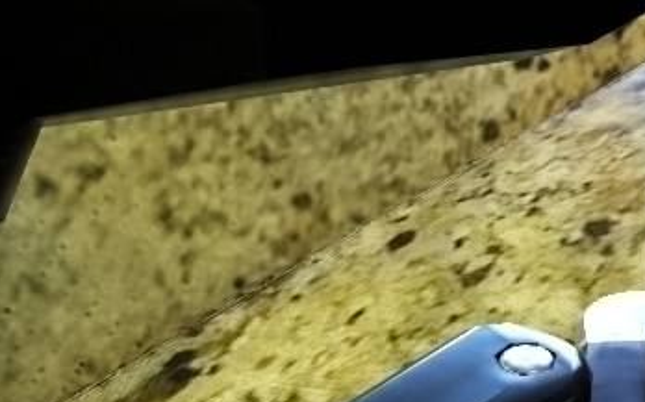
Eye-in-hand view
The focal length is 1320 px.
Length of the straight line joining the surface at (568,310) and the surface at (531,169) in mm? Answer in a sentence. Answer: distance from the surface at (568,310) to the surface at (531,169) is roughly 78mm
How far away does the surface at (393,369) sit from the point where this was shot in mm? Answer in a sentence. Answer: The camera is separated from the surface at (393,369) by 337mm.
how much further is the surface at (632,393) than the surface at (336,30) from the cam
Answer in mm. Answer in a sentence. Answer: The distance from the camera to the surface at (632,393) exceeds that to the surface at (336,30) by 100mm.
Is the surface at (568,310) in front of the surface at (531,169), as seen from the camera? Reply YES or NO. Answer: YES
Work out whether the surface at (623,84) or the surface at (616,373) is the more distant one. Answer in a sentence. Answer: Of the pair the surface at (623,84) and the surface at (616,373), the one farther out is the surface at (623,84).
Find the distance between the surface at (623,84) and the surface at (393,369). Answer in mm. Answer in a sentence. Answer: Going straight from the surface at (623,84) to the surface at (393,369) covers 129mm.
